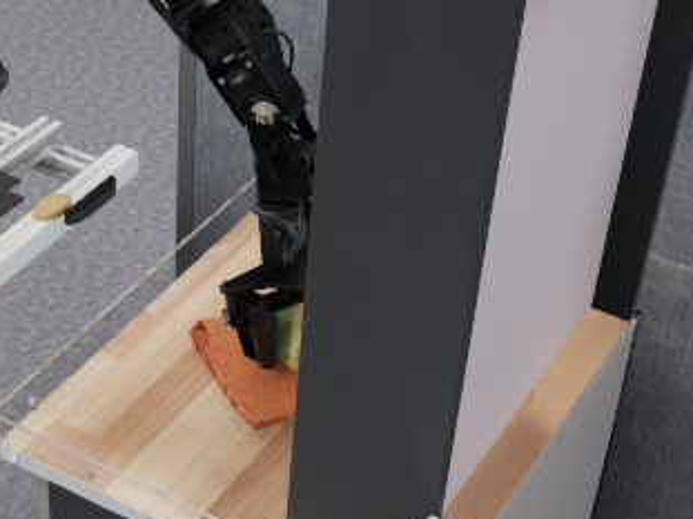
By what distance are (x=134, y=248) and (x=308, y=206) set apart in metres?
1.207

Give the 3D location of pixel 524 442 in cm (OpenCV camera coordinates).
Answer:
(11.4, 11.7, 101.2)

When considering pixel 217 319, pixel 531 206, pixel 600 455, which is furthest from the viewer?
pixel 600 455

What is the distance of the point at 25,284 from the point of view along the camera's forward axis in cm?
206.9

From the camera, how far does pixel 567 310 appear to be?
1.066 m

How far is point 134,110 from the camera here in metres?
2.437

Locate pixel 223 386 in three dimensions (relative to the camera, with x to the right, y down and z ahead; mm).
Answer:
(-80, 83, 1026)

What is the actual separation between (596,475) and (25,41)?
1.623 m

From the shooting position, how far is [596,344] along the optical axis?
1099 millimetres

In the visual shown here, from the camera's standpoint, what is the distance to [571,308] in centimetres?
107.6

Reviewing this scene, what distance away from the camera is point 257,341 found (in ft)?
3.291

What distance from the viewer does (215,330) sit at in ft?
3.460

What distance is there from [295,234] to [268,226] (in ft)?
0.101

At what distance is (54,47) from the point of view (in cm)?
257.3

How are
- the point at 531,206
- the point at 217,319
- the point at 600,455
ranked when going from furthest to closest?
the point at 600,455, the point at 217,319, the point at 531,206

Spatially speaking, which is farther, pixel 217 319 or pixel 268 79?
pixel 217 319

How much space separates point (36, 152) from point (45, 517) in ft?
1.161

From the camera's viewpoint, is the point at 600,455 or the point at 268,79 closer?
the point at 268,79

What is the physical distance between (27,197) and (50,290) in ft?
0.722

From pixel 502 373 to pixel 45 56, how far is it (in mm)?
1732

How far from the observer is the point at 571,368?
1.075 meters

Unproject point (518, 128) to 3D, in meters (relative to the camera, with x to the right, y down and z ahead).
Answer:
(0.088, -0.067, 0.812)
